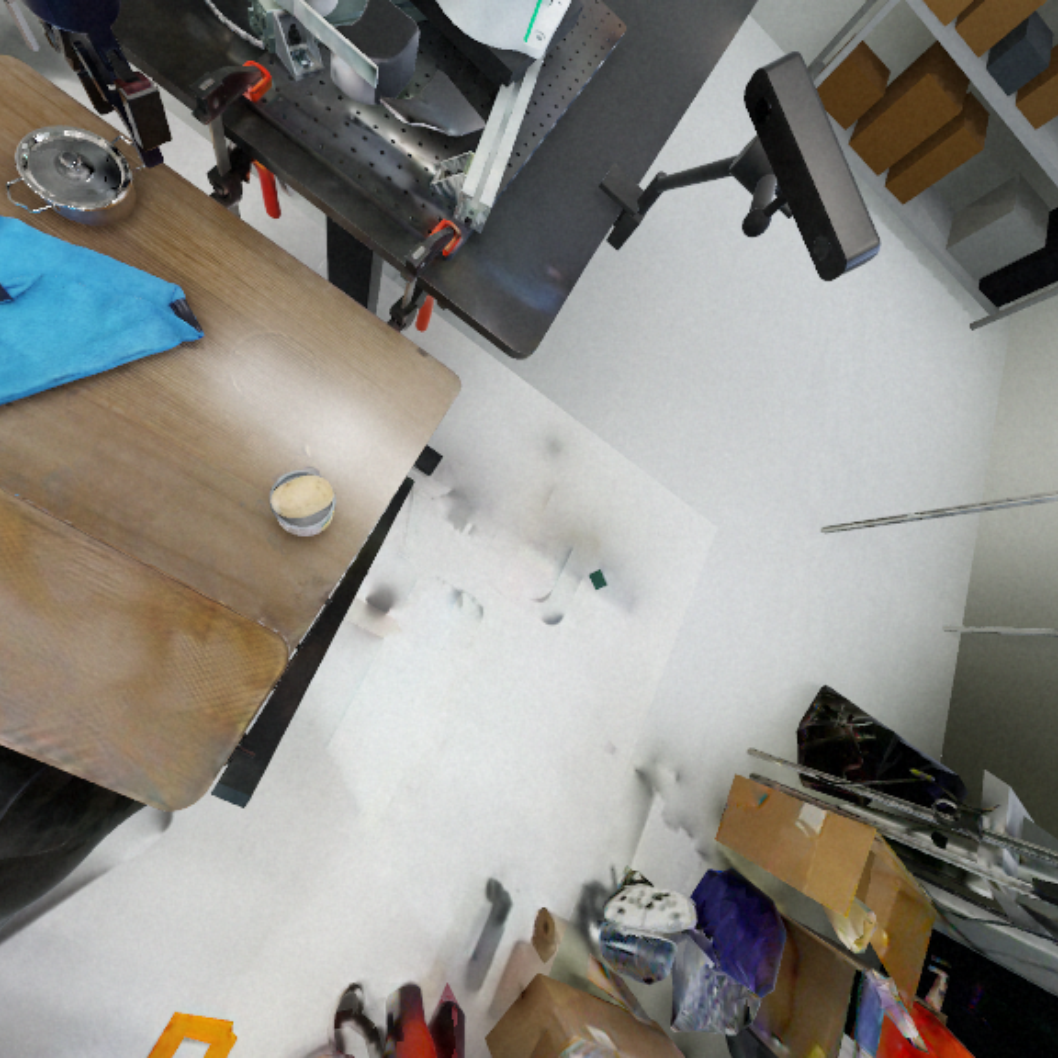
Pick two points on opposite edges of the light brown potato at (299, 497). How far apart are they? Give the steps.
Real span ≈ 6.0 cm
Endpoints: (273, 508), (330, 485)
Span in the image = √((330 − 273)² + (508 − 485)²) = 61 px
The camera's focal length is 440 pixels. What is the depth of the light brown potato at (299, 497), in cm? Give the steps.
Distance from the camera = focal length × real span ÷ span in the image = 440 × 6.0 ÷ 61 = 43.3 cm
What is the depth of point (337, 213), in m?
0.529
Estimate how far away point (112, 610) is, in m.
0.346
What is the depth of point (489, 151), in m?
0.549
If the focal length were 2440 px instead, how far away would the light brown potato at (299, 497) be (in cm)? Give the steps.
Distance from the camera = focal length × real span ÷ span in the image = 2440 × 6.0 ÷ 61 = 240.0 cm
